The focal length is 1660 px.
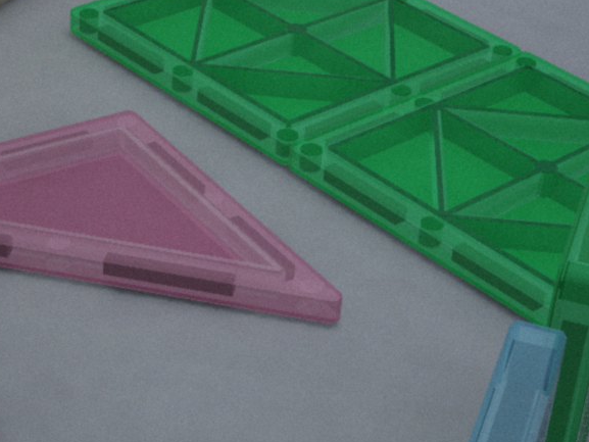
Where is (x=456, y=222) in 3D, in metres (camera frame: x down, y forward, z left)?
(0.000, 0.316, -0.031)

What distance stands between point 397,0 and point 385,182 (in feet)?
0.28

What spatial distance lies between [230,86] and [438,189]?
0.06 meters

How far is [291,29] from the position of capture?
0.38 metres

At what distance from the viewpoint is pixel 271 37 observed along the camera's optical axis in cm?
37.5

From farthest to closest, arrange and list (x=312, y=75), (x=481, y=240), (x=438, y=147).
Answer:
(x=312, y=75) > (x=438, y=147) > (x=481, y=240)

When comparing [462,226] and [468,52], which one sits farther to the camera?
[468,52]

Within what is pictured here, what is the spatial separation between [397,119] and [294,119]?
2.2 cm

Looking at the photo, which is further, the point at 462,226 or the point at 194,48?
the point at 194,48

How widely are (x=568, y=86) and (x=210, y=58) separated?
7.9 centimetres

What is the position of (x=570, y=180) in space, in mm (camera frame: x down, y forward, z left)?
(-8, 333, -55)

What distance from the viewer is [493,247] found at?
0.31 meters

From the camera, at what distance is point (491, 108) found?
1.165 ft

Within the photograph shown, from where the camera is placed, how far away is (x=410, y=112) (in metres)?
0.35

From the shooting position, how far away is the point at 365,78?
0.36 meters

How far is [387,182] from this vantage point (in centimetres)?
32.6

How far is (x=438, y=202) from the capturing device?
321 millimetres
